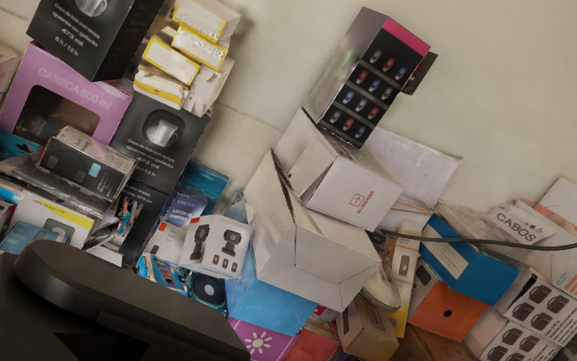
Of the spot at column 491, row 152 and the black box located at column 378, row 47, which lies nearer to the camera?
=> The black box located at column 378, row 47.
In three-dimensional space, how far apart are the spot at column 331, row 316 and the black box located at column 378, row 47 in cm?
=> Roughly 49.4 cm.
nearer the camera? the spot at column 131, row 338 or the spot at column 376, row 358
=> The spot at column 131, row 338.
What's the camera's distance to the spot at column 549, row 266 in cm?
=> Roughly 93.0 cm.
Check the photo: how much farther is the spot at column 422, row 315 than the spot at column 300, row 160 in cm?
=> Roughly 16.2 cm.
